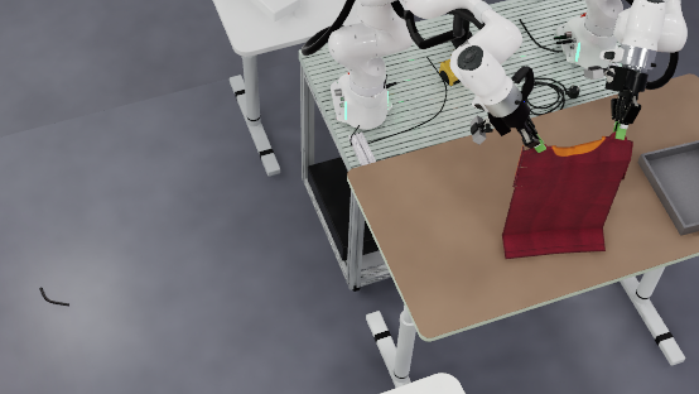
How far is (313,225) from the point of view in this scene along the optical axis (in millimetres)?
4143

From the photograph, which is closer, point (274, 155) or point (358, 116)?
point (358, 116)

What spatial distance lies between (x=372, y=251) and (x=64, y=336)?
115.5 cm

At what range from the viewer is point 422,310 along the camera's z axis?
2897mm

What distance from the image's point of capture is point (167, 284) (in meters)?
3.967

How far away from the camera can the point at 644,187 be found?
3.162m

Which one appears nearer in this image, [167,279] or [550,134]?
[550,134]

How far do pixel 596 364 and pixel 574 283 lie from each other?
97.3cm

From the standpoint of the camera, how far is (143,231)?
4103 mm

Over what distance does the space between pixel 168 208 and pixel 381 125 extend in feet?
3.737

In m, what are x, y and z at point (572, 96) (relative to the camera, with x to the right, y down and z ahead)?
(0.725, -0.327, 3.502)

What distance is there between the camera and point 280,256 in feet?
13.300

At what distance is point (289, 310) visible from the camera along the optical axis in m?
3.920

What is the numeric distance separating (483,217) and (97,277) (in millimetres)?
1621

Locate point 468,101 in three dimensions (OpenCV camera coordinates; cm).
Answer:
(38.9, -31.1, 349.4)

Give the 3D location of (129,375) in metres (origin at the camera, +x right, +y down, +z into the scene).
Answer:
(-0.777, 0.630, 3.745)

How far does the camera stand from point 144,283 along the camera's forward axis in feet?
13.016

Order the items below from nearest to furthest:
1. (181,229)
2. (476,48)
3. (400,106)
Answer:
(476,48), (400,106), (181,229)

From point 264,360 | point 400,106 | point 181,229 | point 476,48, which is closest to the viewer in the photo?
point 476,48

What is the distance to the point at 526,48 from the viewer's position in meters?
3.643

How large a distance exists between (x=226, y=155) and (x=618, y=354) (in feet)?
5.587

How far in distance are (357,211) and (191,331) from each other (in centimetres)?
83.5

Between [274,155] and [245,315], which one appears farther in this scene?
[274,155]
